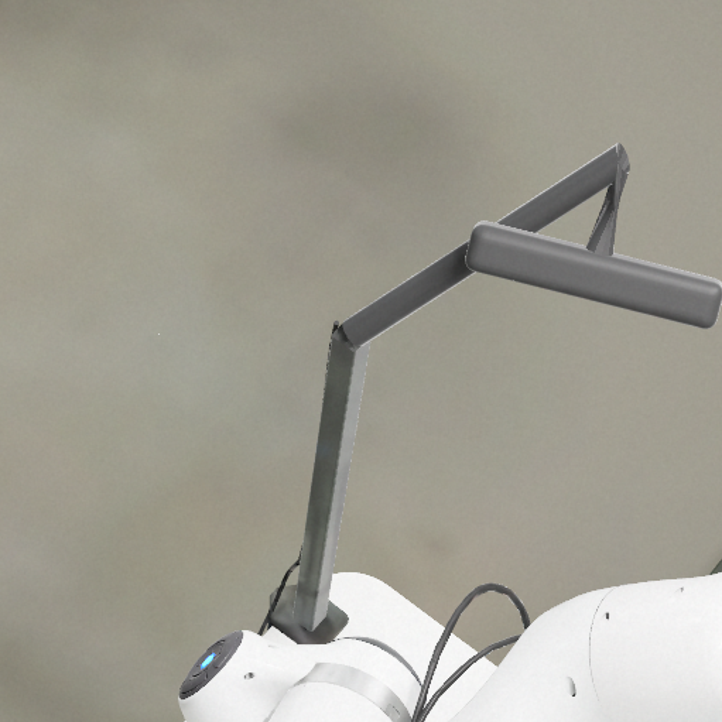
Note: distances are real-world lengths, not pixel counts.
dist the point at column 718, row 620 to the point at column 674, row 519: 141 centimeters
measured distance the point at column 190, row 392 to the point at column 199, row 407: 2 centimeters
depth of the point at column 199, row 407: 353 centimeters
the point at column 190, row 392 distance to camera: 354 centimeters
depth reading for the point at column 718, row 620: 209 centimeters
